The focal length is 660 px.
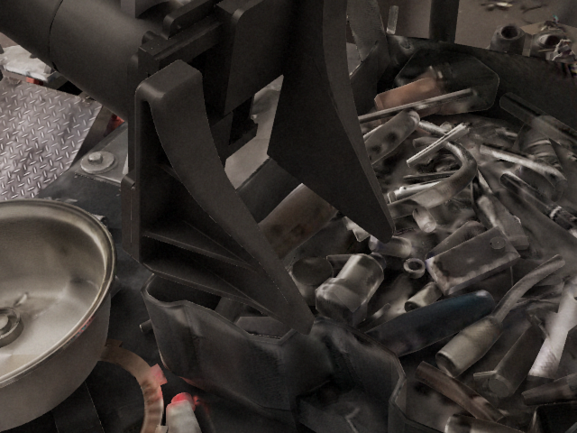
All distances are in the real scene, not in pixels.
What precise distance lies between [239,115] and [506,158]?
0.277m

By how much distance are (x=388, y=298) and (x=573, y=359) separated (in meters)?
0.123

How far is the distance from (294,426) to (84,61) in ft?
0.883

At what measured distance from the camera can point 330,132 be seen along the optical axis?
0.299 metres

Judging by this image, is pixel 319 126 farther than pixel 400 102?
No

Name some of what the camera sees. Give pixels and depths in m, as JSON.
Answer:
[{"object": "brown clutch plate", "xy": [154, 394], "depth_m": 0.423}]

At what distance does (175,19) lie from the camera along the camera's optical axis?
0.763ft

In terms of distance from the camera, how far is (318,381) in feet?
1.348

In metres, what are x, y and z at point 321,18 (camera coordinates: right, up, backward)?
(0.013, 0.081, -0.268)

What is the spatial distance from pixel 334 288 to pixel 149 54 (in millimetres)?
217

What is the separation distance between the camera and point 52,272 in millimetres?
503

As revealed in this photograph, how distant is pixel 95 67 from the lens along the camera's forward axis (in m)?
0.272

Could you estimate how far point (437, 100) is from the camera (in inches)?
22.75

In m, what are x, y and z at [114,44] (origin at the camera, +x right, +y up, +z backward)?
(-0.070, 0.069, -0.266)

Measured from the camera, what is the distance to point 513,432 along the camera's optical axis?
13.76 inches

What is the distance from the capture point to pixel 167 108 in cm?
21.2

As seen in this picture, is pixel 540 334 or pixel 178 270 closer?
pixel 178 270

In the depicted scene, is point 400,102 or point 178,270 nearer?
point 178,270
